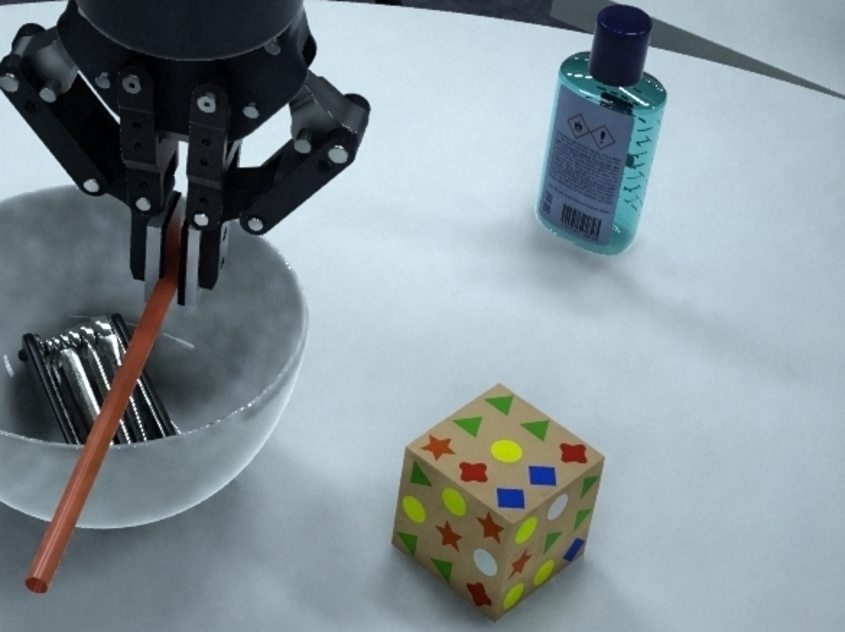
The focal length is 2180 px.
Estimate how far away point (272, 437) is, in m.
0.882
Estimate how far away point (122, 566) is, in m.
0.826
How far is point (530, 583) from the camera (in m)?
0.822
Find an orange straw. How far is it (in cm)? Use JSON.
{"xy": [87, 478], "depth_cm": 70.1}
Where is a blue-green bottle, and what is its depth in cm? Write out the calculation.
Position in the image: (601, 194)
Edge pixels: (546, 141), (652, 165)
Size in the image = √((652 − 546)² + (165 − 141)²) = 109 px
Real size ≈ 4.8 cm
Depth = focal length × real size ÷ size in the image = 2180 × 4.8 ÷ 109 = 96.0 cm
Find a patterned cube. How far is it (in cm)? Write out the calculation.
Position in the image: (509, 527)
Edge pixels: (435, 577), (554, 421)
Size in the image = √((554 − 435)² + (577 − 421)²) = 196 px
Real size ≈ 7.4 cm
Depth = focal length × real size ÷ size in the image = 2180 × 7.4 ÷ 196 = 82.3 cm
